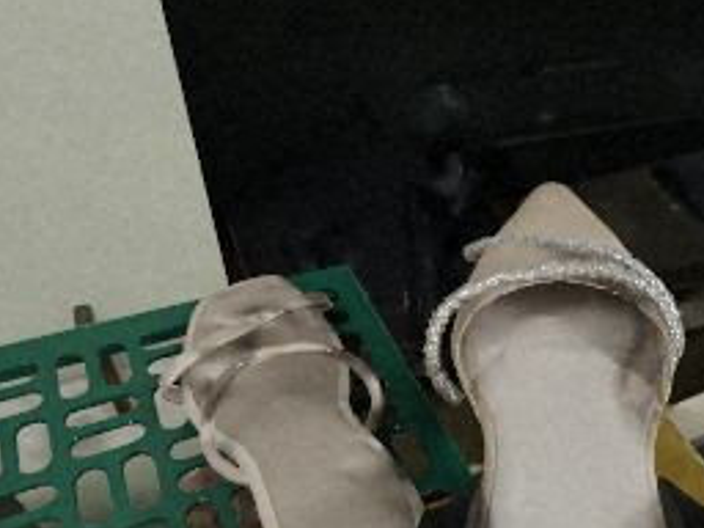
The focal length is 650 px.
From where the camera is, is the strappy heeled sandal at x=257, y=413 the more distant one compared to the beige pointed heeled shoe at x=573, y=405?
yep
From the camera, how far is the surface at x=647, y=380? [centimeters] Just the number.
23.7
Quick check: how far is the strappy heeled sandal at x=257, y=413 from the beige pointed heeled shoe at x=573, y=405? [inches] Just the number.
7.0
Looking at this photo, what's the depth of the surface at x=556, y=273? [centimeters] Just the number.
26.2
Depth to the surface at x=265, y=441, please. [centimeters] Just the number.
30.6
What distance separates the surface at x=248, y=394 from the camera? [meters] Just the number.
0.369
